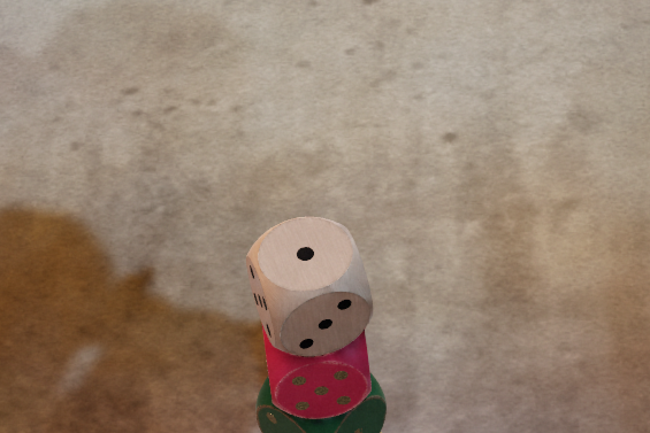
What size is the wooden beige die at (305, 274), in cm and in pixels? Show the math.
Actual size ≈ 6.7 cm
Endpoints: (289, 219), (329, 352)
Apparent size = √((329 − 289)² + (352 − 219)²) = 139 px
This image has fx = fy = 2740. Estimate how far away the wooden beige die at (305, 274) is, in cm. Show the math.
Distance = focal length × actual size ÷ apparent size = 2740 × 6.7 ÷ 139 = 132.1 cm
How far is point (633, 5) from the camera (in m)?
1.68
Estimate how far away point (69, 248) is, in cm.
158.7
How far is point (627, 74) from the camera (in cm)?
163.8
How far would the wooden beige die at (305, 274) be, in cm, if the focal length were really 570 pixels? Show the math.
Distance = focal length × actual size ÷ apparent size = 570 × 6.7 ÷ 139 = 27.5 cm
